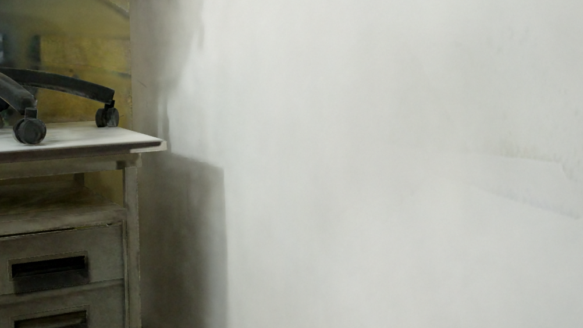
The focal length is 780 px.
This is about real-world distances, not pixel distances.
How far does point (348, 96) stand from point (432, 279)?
33.3 centimetres

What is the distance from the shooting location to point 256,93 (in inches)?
62.56

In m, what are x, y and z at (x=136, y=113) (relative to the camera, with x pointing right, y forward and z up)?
(-0.486, 2.442, 0.160)

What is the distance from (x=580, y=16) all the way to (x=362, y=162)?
475mm

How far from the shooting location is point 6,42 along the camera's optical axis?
2.297 metres

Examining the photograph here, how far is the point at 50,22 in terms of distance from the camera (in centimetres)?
234.7

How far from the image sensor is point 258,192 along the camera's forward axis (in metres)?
1.608

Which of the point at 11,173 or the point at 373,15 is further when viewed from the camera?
the point at 11,173

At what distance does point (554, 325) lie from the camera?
0.885m

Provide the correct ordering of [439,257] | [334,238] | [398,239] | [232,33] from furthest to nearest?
[232,33]
[334,238]
[398,239]
[439,257]

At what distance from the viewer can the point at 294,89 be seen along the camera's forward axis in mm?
1433

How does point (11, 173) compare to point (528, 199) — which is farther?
point (11, 173)

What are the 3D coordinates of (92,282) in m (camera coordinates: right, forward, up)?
(-0.435, 1.702, -0.258)

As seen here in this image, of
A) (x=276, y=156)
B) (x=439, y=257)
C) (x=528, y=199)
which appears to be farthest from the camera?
(x=276, y=156)

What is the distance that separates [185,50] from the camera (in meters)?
1.973

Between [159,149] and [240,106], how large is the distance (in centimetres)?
20.3

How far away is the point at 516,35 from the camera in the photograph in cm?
90.8

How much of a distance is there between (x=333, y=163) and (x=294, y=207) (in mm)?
179

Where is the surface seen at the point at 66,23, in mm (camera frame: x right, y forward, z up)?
(-689, 2367, 430)

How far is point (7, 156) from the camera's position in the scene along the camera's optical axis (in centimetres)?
156.0

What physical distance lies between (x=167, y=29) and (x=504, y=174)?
135.6 cm

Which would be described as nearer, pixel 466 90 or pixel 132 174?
pixel 466 90

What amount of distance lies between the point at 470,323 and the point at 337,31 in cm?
51.6
